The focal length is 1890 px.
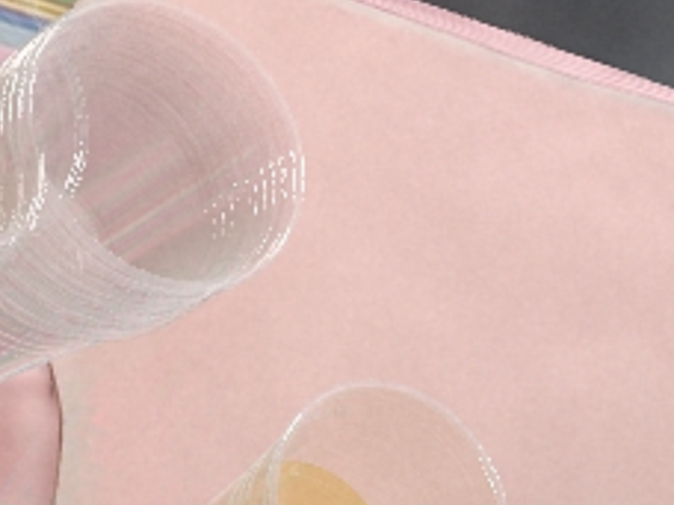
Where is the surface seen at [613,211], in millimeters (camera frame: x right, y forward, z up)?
(93, 630, 14)

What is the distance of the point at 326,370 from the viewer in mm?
534

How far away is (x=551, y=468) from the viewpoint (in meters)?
0.565

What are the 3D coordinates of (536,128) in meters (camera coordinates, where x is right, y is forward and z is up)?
(0.066, 0.629, 0.042)

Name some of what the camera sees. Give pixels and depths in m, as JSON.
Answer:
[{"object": "clear plastic cups", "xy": [202, 107], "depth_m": 0.436}]

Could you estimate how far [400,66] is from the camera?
0.604 m

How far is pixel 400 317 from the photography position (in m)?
0.556

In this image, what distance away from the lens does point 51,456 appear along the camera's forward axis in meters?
0.485

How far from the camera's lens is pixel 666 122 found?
2.189 feet

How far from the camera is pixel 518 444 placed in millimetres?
562

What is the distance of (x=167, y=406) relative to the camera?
504mm
